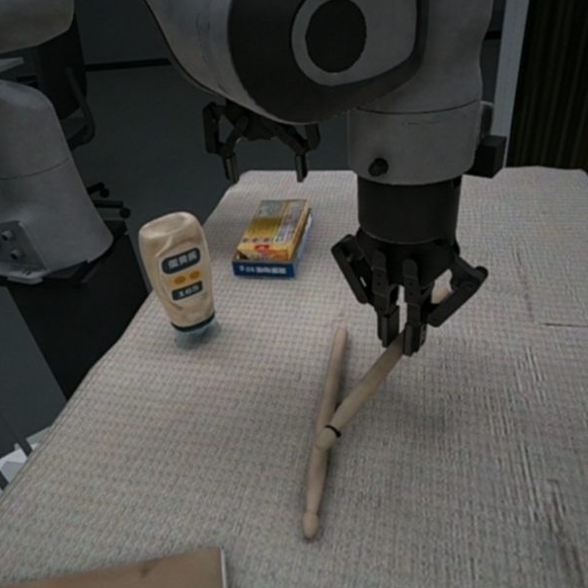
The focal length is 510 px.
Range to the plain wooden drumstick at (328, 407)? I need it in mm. 469
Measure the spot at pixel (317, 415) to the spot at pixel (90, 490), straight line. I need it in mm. 212
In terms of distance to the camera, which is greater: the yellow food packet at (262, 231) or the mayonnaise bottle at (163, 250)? yellow food packet
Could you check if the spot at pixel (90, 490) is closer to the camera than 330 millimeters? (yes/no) No.
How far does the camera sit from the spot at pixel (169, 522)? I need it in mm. 409
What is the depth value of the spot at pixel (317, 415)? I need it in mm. 484
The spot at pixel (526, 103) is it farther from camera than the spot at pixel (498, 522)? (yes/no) Yes.
